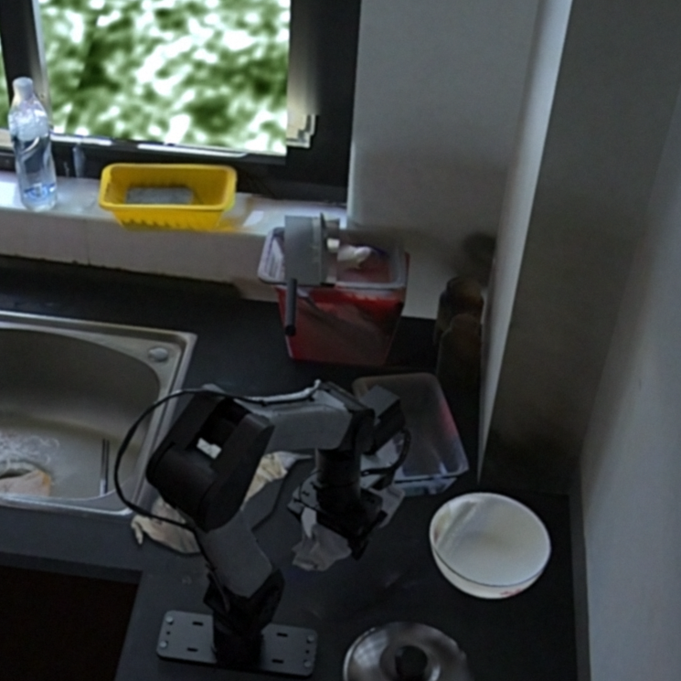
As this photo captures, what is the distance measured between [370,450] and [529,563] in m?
0.294

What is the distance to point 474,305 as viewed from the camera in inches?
76.47

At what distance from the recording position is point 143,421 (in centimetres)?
204.1

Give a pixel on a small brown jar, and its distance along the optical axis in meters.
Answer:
(455,375), 1.916 meters

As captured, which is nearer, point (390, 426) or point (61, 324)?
point (390, 426)

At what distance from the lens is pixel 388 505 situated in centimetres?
164.1

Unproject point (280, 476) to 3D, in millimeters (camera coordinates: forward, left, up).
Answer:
(1775, 88, -199)

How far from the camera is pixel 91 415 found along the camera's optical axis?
2091 millimetres

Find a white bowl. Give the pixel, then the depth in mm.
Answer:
[518, 545], 1682 mm

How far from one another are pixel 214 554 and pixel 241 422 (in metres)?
0.197

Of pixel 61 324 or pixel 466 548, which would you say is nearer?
pixel 466 548

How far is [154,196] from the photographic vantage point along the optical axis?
79.31 inches

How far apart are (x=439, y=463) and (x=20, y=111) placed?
2.794 feet

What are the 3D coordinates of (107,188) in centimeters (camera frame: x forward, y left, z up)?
(196.9, 37.9, 24.8)

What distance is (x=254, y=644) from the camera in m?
1.511

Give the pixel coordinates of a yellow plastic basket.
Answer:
(196, 218)

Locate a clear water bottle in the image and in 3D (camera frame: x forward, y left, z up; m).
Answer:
(39, 182), at (1.976, 0.493, 0.260)

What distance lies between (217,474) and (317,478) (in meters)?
0.307

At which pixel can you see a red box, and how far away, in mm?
[327,321], 1902 mm

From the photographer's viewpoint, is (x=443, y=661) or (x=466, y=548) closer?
(x=443, y=661)

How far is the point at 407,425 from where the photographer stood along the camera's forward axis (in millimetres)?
1875

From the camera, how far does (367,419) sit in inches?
56.73

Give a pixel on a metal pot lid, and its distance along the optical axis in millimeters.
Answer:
[404, 661], 1508 millimeters
